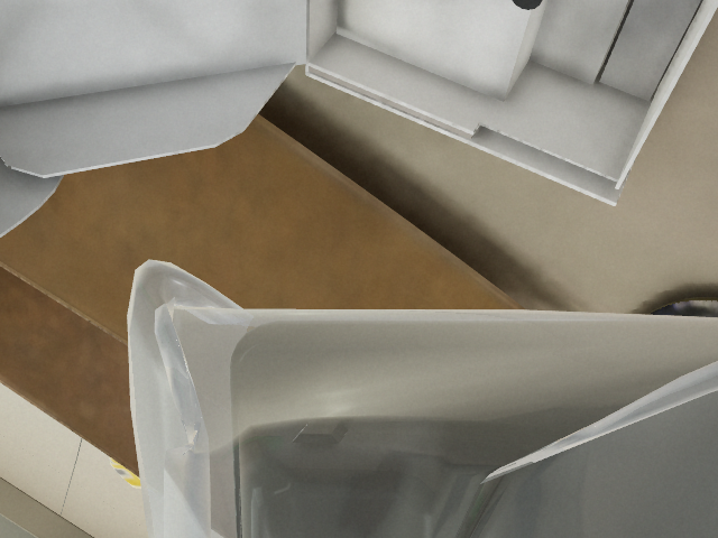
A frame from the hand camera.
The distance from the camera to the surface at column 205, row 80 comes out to 321 mm.
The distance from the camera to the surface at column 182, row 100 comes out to 313 mm.
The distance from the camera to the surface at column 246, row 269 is 426 mm.
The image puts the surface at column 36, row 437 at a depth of 1802 mm.
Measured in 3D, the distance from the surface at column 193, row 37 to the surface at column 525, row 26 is 131 mm.
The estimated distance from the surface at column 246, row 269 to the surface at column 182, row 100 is 133 mm.
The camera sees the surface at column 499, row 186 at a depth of 442 mm.
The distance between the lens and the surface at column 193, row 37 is 305 mm.
